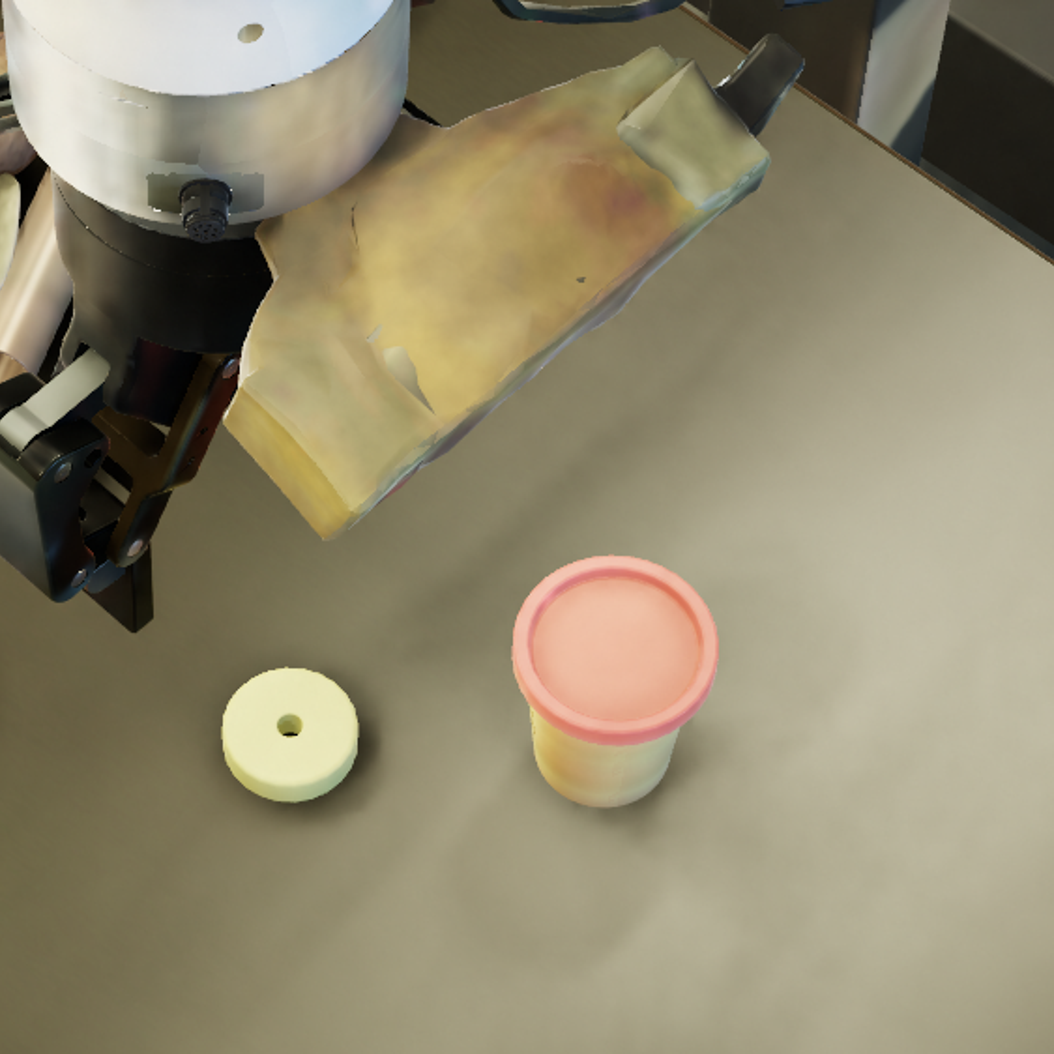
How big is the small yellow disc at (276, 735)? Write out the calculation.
True size ≈ 3.7 cm
Opposite edges: (223, 735), (357, 735)
Size in pixels = 357 − 223 = 134 px
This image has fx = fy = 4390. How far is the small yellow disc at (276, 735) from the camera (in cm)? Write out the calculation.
Distance = focal length × true size / size in pixels = 4390 × 3.7 / 134 = 121.2 cm
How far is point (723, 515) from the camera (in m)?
1.245
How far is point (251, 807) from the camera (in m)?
1.197
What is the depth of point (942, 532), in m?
1.242
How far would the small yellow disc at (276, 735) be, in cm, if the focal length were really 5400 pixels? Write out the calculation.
Distance = focal length × true size / size in pixels = 5400 × 3.7 / 134 = 149.1 cm
